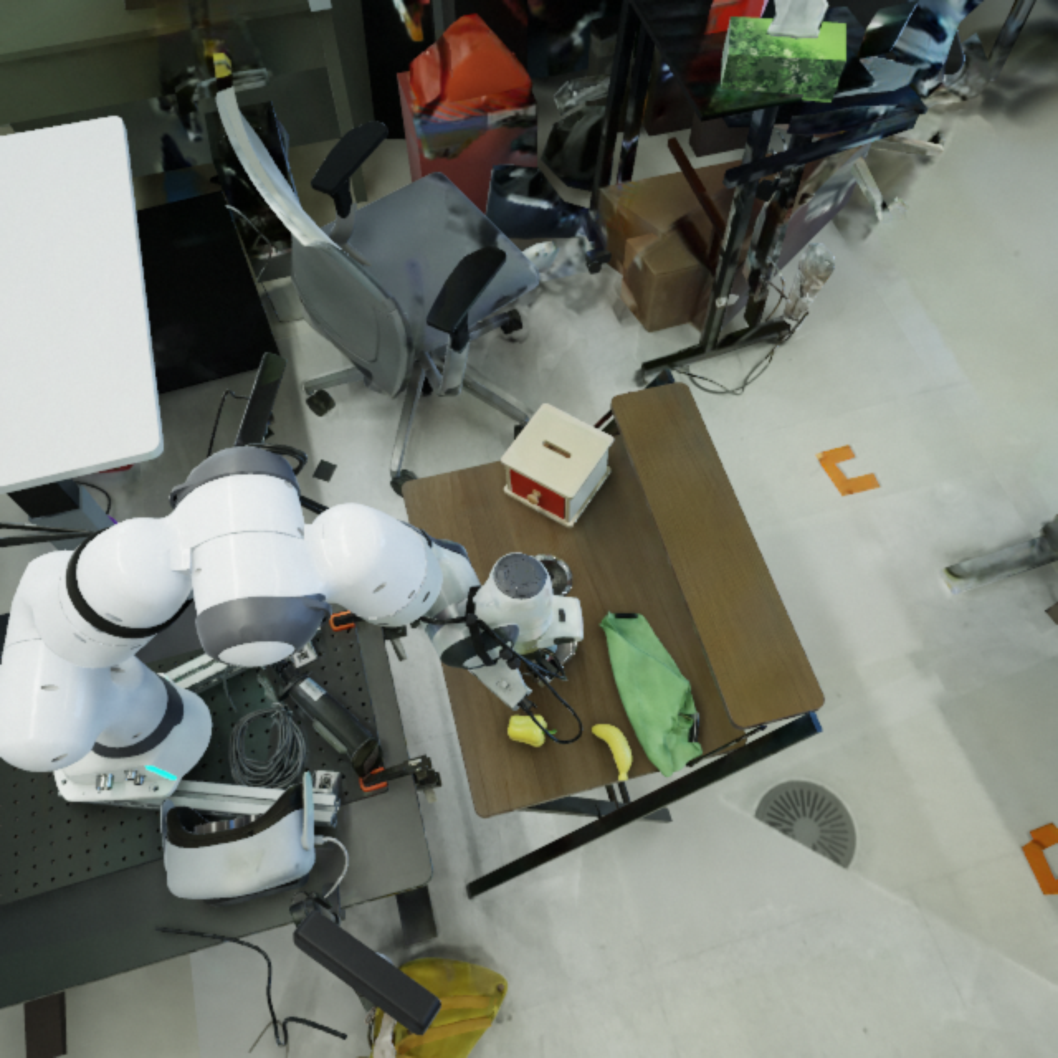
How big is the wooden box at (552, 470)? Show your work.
True size ≈ 18.3 cm
Endpoints: (532, 508), (580, 420)
Size in pixels = sqrt((580 - 532)^2 + (508 - 420)^2) = 100 px
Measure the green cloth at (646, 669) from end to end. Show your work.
True size ≈ 26.6 cm
Endpoints: (624, 613), (684, 765)
Size in pixels = sqrt((684 - 624)^2 + (765 - 613)^2) = 163 px
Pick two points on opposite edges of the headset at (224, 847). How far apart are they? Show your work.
True size ≈ 21.1 cm
Endpoints: (163, 859), (313, 830)
Size in pixels = sqrt((313 - 163)^2 + (859 - 830)^2) = 153 px
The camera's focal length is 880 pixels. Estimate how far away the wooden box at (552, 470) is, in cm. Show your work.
Depth = focal length * true size / size in pixels = 880 * 18.3 / 100 = 161.0 cm
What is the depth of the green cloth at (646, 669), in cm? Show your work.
Depth = focal length * true size / size in pixels = 880 * 26.6 / 163 = 143.6 cm
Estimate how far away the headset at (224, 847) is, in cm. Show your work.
Depth = focal length * true size / size in pixels = 880 * 21.1 / 153 = 121.4 cm
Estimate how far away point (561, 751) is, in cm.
141.3
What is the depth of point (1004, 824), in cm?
203.6
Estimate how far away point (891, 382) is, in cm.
263.5
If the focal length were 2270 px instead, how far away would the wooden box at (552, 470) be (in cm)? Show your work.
Depth = focal length * true size / size in pixels = 2270 * 18.3 / 100 = 415.4 cm
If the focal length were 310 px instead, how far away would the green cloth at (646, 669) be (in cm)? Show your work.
Depth = focal length * true size / size in pixels = 310 * 26.6 / 163 = 50.6 cm
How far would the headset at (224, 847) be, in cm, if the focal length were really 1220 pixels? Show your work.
Depth = focal length * true size / size in pixels = 1220 * 21.1 / 153 = 168.2 cm
